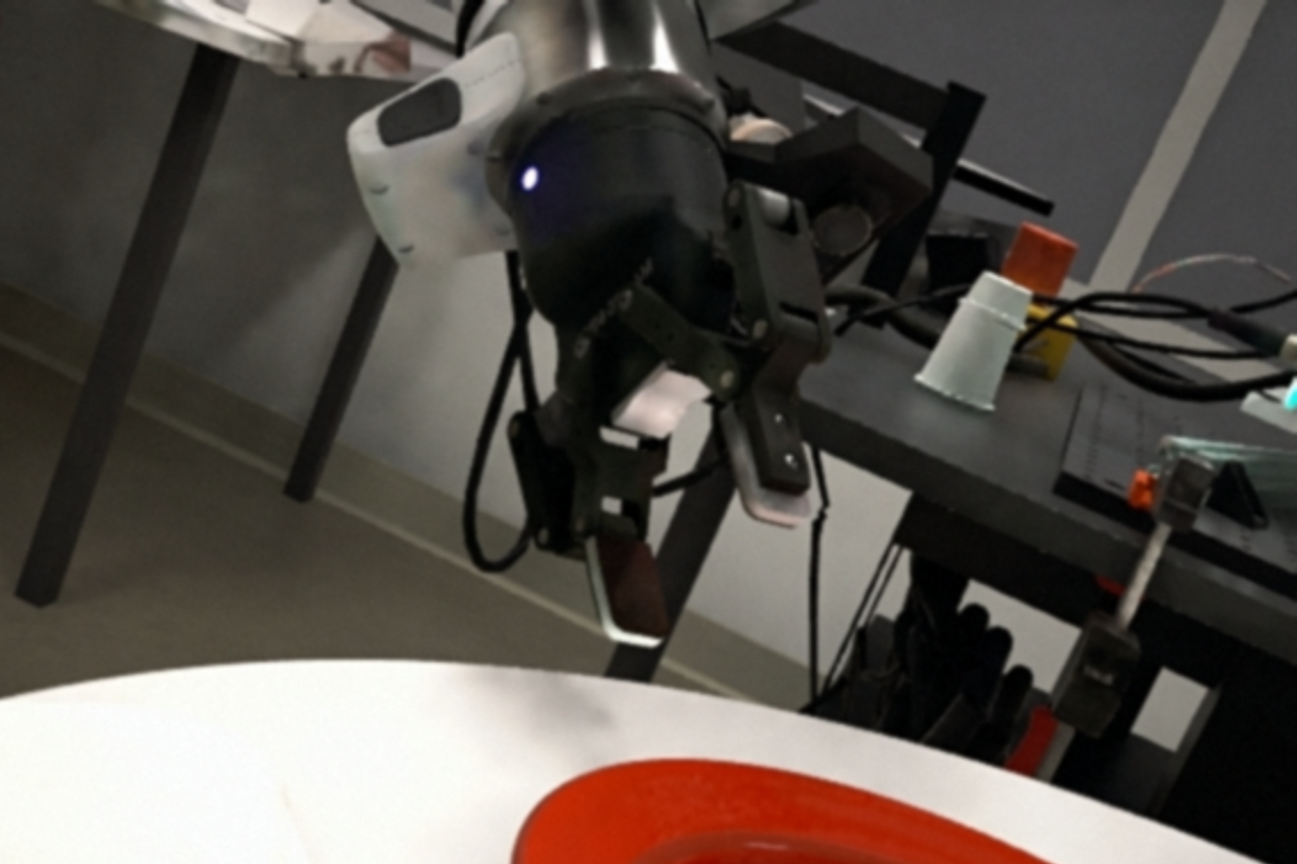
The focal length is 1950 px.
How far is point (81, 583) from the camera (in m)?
2.47
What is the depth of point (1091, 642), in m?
0.82
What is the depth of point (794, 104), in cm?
180.8
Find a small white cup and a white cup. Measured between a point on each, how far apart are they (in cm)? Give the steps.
Small white cup: pixel (991, 296), depth ≈ 102.0 cm
White cup: pixel (965, 360), depth ≈ 102.3 cm
Gap across the image ≈ 3.6 cm
Depth gap = 102.3 - 102.0 = 0.3 cm
Straight-line distance = sqrt(gap across the image^2 + depth gap^2) = sqrt(3.6^2 + 0.3^2) = 3.6 cm
